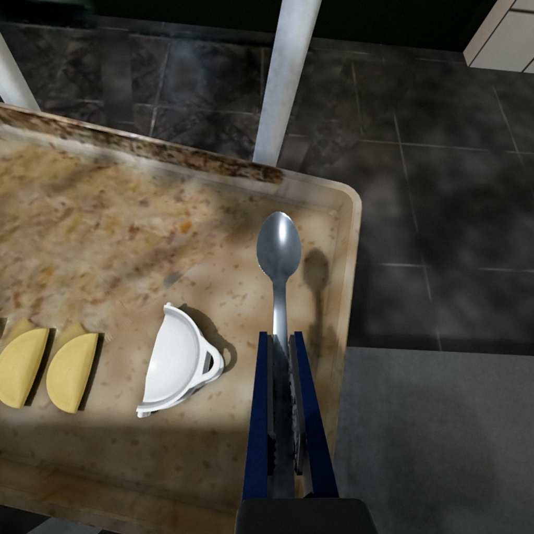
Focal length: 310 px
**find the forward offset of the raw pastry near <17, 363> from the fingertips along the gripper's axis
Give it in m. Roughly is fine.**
0.05

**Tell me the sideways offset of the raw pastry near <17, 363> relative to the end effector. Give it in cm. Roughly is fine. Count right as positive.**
-19

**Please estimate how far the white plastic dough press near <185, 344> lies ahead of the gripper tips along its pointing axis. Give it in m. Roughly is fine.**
0.07

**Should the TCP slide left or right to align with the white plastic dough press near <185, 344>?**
left

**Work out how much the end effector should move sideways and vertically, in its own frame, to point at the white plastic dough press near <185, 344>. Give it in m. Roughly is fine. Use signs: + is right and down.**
(-0.07, 0.05)

